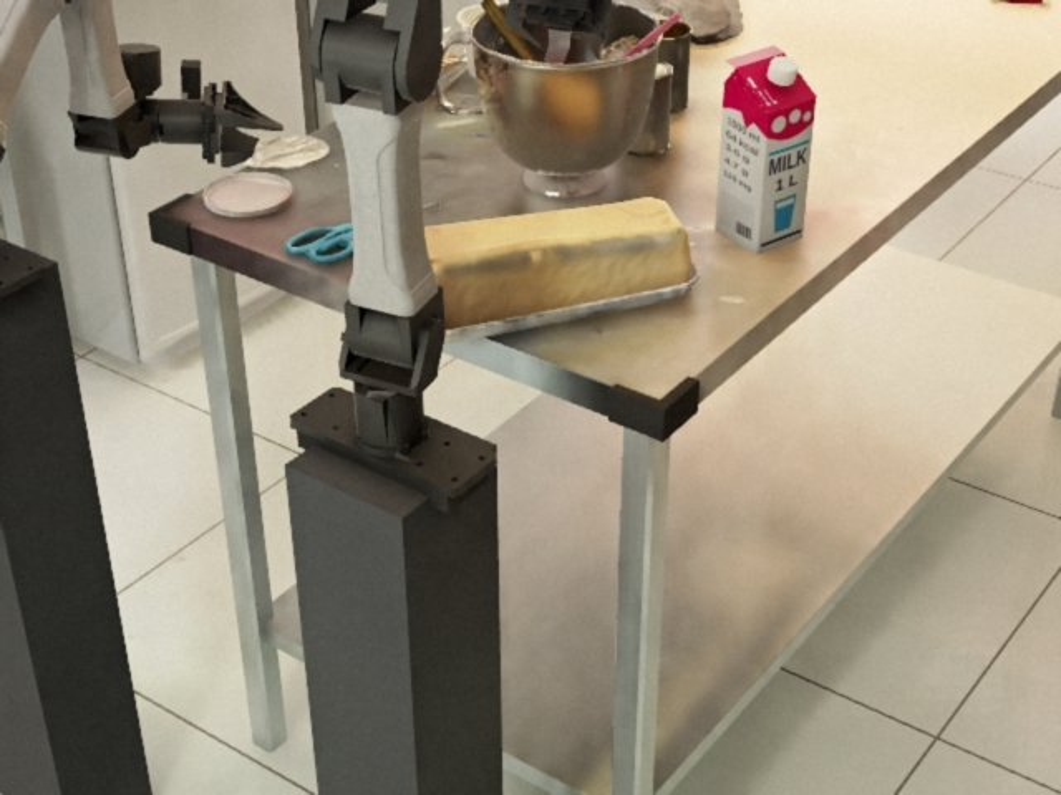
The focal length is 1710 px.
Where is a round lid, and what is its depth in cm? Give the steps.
Position in the image: (261, 189)
Edges: (204, 194), (293, 194)
Size in the image = 293 - 204 = 89 px
Actual size ~ 10.6 cm
Depth = focal length * actual size / size in the image = 1710 * 10.6 / 89 = 203.7 cm
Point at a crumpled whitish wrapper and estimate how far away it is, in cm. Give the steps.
Position in the image: (287, 148)
Edges: (254, 152), (327, 152)
Size in the image = 327 - 254 = 73 px
Actual size ~ 9.1 cm
Depth = focal length * actual size / size in the image = 1710 * 9.1 / 73 = 213.2 cm
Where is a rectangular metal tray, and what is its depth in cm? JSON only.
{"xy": [529, 323], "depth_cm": 176.0}
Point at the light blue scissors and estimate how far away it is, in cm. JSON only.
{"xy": [339, 237], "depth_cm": 192.3}
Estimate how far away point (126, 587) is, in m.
2.77
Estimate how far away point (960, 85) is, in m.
2.30
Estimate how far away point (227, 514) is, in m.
2.23
